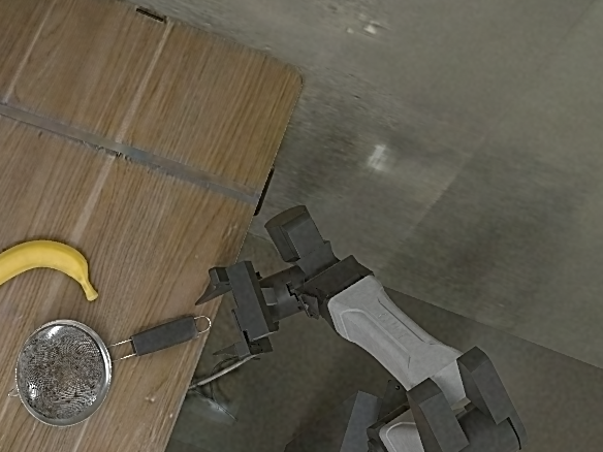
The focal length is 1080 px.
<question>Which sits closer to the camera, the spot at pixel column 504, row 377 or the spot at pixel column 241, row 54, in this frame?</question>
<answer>spot at pixel column 241, row 54</answer>
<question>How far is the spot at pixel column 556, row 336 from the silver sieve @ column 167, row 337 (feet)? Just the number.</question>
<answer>3.8</answer>
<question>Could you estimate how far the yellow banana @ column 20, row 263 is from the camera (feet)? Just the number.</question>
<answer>4.8</answer>
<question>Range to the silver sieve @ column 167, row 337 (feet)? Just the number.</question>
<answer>4.8</answer>
